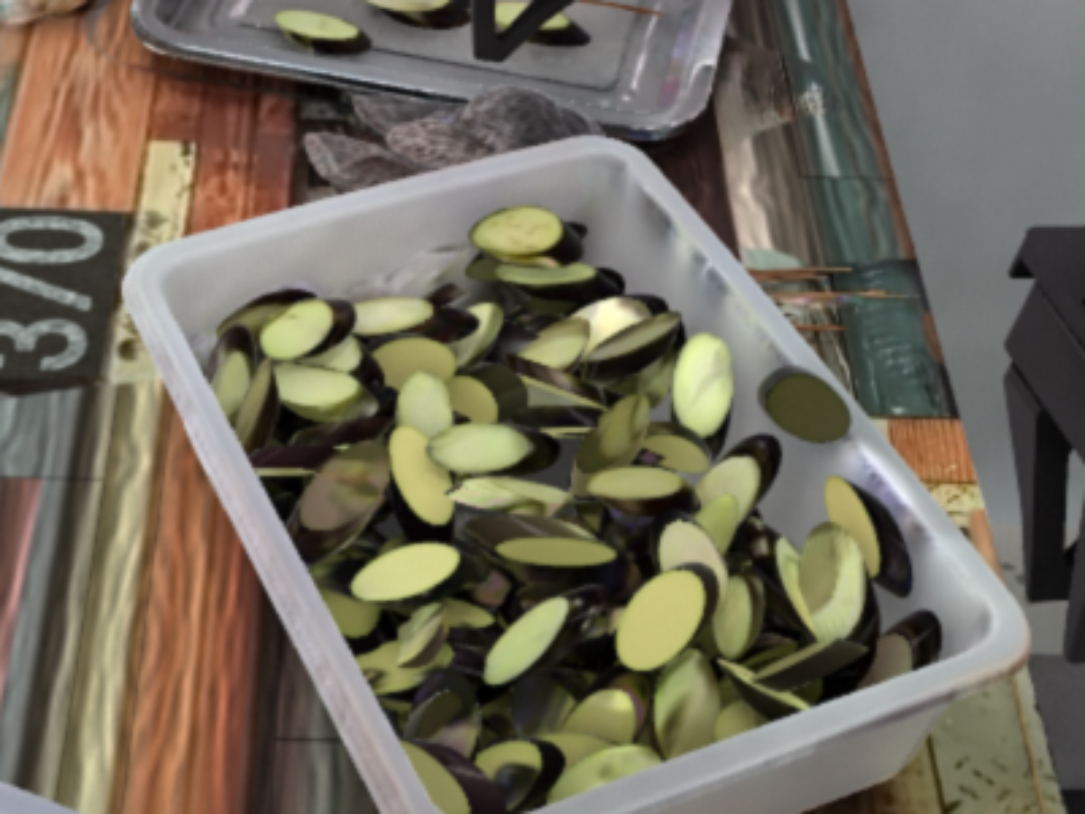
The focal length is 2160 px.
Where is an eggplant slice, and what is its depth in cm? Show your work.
Position in the image: (661, 609)
Edges: (622, 660), (712, 571)
Apparent size = √((712 - 622)² + (660 - 571)²) = 127 px
True size ≈ 4.9 cm
Depth = focal length × true size / apparent size = 2160 × 4.9 / 127 = 83.3 cm
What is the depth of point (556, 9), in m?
0.980
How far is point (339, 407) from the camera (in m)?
0.875
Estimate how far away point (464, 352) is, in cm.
92.2
